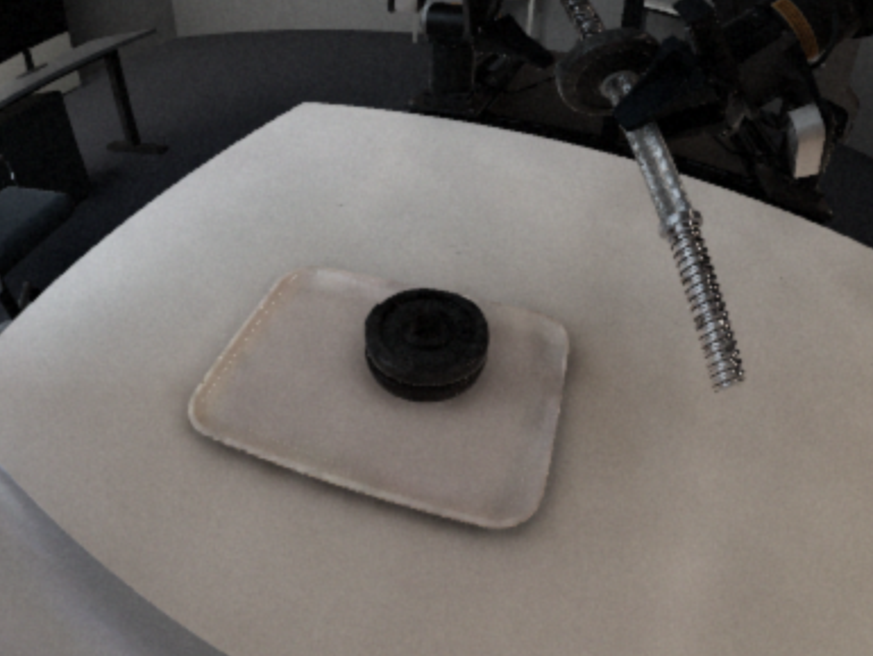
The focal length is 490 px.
Operator: Looking at the black plate at pixel (429, 357), how wide is it in centimeters? Digits only.
Robot: 9.0
